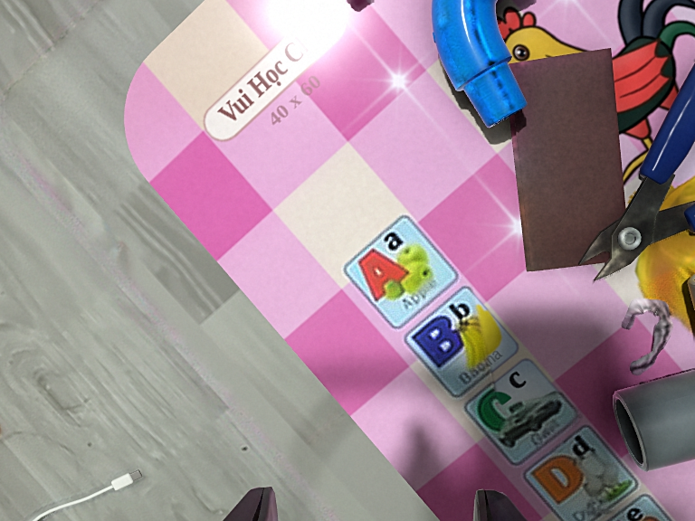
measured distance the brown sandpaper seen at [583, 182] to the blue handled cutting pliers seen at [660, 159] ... 0.024 m
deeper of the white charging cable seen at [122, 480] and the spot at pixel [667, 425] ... the white charging cable seen at [122, 480]
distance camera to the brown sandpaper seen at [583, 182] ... 0.228 m
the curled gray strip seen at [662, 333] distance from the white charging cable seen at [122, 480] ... 0.476 m
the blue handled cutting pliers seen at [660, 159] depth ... 0.219 m
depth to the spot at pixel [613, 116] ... 0.225 m
